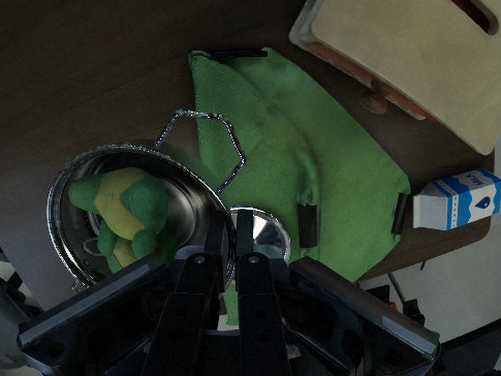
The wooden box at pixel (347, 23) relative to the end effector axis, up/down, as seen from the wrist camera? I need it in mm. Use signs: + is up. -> 101
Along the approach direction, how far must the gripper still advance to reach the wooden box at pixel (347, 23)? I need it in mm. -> 34
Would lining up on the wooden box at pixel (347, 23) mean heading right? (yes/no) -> Yes.
